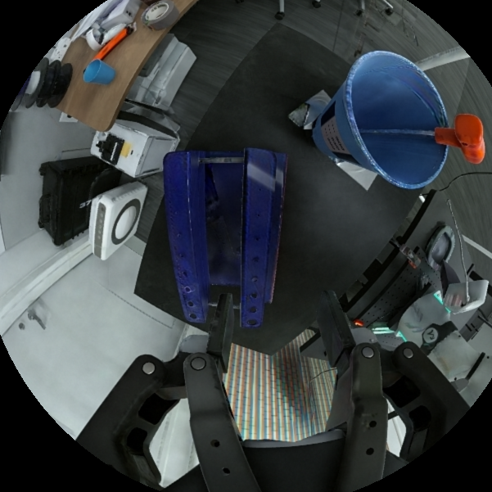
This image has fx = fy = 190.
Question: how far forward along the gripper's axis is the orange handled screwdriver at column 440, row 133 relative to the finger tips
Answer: about 1.3 cm

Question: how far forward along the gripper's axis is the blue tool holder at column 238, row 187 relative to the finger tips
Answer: about 14.9 cm

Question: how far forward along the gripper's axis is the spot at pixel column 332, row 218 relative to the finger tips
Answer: about 14.9 cm

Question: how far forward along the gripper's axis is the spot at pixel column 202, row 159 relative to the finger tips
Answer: about 9.7 cm

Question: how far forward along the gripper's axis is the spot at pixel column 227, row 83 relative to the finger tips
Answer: about 15.5 cm

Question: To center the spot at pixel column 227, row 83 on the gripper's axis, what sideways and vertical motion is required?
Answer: left 4.6 cm, up 16.9 cm

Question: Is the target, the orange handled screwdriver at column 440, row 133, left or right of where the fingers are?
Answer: right

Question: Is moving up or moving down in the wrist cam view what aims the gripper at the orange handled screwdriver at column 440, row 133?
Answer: up

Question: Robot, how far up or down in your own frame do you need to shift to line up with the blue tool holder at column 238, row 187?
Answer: up 3.6 cm

